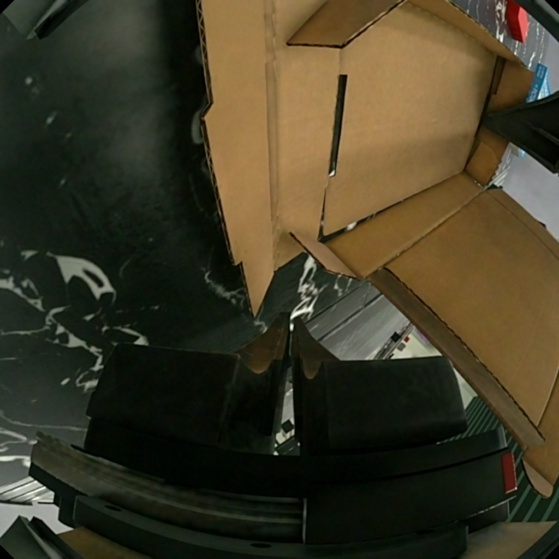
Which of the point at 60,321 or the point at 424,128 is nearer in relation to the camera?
the point at 60,321

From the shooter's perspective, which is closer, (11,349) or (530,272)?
(11,349)

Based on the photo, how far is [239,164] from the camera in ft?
0.21

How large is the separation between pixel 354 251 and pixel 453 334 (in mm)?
76

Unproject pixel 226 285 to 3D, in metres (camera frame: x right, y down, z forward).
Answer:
(-0.025, 0.003, 0.124)

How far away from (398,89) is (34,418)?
25.6 centimetres

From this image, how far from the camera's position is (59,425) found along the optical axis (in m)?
0.11

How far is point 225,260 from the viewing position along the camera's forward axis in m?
0.11

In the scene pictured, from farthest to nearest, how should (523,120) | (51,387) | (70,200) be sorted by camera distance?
(523,120)
(51,387)
(70,200)

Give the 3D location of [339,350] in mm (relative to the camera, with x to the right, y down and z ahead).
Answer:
(92, 108, 387)

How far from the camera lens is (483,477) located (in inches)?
0.77

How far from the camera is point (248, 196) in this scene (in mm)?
77

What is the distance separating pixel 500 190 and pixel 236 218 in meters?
0.28

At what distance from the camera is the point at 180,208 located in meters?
0.08

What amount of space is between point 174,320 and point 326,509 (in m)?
0.11

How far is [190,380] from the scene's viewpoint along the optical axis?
1.24 inches

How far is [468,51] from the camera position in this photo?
9.3cm
